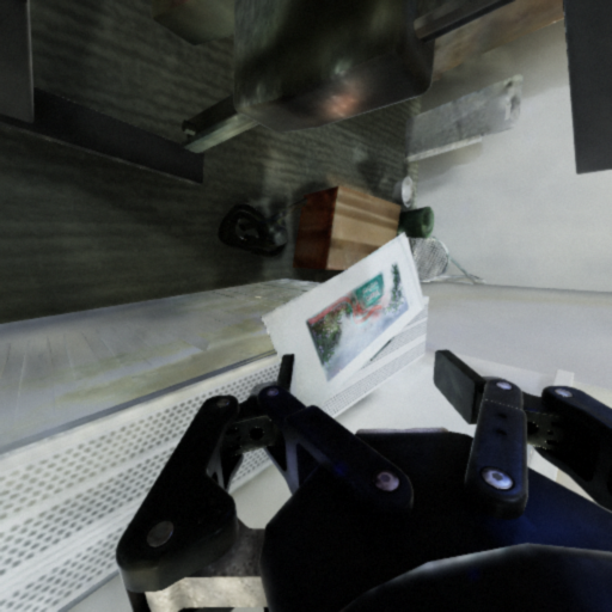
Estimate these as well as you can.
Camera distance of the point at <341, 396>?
approximately 34.9 cm
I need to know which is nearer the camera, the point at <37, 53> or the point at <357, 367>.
the point at <357, 367>
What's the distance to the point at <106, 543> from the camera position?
approximately 18.3 cm
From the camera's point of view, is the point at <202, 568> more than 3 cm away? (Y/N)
Y
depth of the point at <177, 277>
approximately 70.7 cm
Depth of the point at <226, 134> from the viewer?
approximately 12.3 cm
